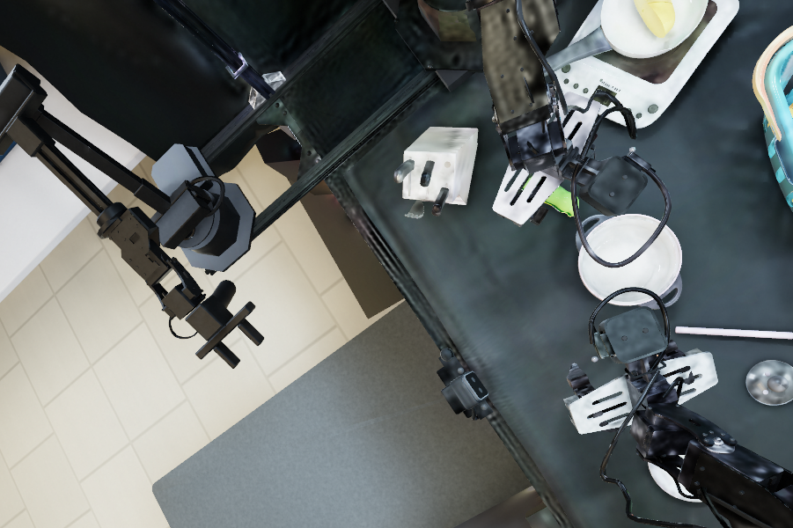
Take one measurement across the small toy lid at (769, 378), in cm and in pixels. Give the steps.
True size ≈ 5.5 cm
Endpoints: (769, 360), (769, 404)
Size in pixels = 404 - 360 = 44 px
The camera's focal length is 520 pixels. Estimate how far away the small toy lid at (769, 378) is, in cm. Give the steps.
Depth = focal length · true size / size in pixels = 520 · 5.5 / 44 = 65.0 cm
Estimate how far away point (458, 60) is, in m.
0.754
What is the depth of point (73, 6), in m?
0.671
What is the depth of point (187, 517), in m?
1.873
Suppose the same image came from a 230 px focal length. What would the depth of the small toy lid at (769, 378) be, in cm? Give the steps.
Depth = focal length · true size / size in pixels = 230 · 5.5 / 44 = 28.8 cm
